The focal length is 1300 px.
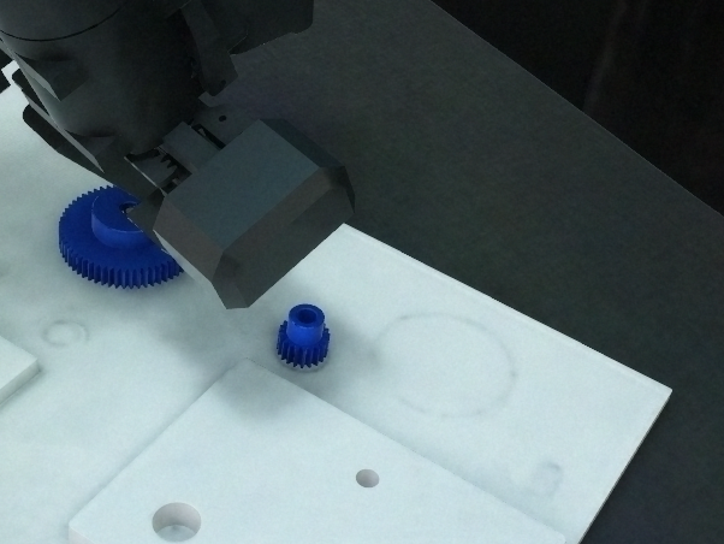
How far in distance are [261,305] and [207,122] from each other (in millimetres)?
123

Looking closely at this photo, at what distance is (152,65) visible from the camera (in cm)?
44.7

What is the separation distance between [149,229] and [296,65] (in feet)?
0.907

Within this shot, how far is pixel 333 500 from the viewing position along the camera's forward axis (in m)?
0.489

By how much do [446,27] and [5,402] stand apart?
38.1 centimetres

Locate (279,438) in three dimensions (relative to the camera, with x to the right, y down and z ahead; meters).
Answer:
(-0.032, 0.064, 0.508)

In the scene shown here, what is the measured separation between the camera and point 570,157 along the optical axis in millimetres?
701

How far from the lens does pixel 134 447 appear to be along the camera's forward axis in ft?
1.685

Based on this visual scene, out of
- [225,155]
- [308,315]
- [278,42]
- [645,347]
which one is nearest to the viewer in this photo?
[225,155]

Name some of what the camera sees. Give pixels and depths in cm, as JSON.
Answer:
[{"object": "small blue gear", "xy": [309, 326], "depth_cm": 54.5}]

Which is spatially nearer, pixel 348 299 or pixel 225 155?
pixel 225 155

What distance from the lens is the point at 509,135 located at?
71.1 centimetres

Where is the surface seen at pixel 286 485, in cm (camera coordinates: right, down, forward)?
(-2.8, 8.0, 49.1)

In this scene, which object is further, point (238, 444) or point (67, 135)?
point (238, 444)

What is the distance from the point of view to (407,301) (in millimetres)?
594

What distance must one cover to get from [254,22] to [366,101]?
248 millimetres

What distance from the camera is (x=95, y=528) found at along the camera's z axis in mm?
467

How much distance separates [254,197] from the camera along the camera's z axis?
1.449 ft
